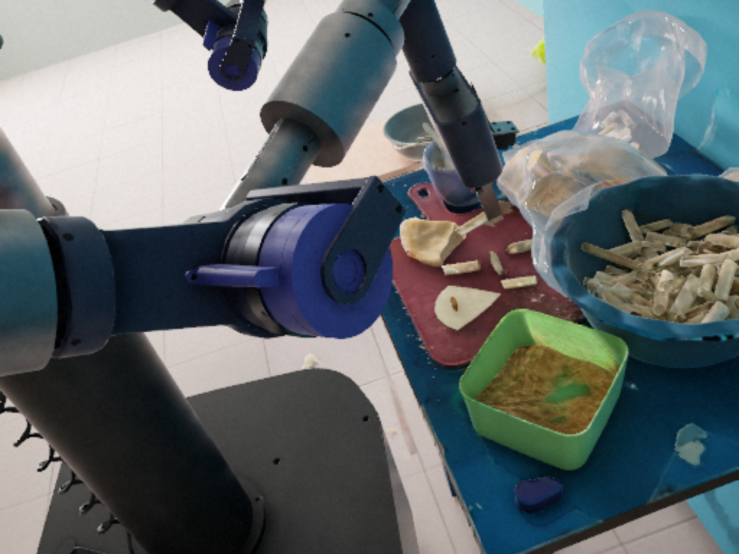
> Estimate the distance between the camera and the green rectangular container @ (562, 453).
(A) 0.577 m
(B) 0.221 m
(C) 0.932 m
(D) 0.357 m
A
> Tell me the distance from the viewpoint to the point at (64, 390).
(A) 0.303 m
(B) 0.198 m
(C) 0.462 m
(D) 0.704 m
D
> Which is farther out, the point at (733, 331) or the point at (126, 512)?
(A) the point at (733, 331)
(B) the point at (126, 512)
B
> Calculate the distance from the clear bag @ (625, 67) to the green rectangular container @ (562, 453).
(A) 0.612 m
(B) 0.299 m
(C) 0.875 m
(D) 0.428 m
A
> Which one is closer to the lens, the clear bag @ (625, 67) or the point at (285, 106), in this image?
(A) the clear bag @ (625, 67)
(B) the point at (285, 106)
B
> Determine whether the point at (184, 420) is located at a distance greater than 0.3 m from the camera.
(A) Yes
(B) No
A
